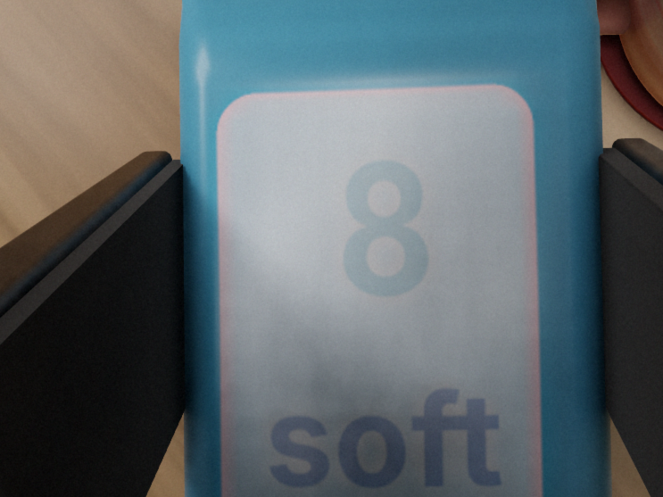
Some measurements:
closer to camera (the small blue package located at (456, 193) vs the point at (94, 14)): small blue package located at (456, 193)
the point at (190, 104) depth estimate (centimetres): 8
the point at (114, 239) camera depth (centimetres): 6
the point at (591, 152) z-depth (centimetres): 8
